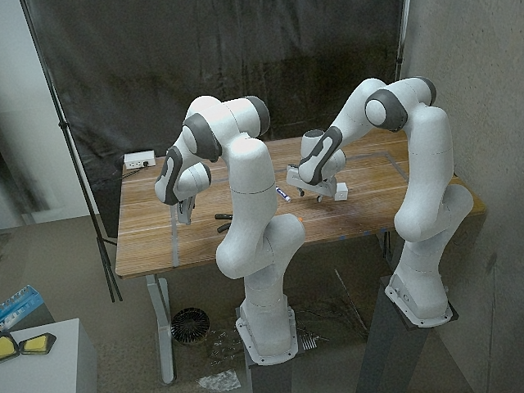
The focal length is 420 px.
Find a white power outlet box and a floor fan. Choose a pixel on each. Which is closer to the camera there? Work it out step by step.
White power outlet box: at (149, 160), depth: about 199.9 cm
Floor fan: at (196, 326), depth: about 224.3 cm
Comparison: 199.9 < 224.3
Answer: white power outlet box
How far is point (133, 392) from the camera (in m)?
2.063
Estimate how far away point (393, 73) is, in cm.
213.6
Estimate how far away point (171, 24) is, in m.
1.695
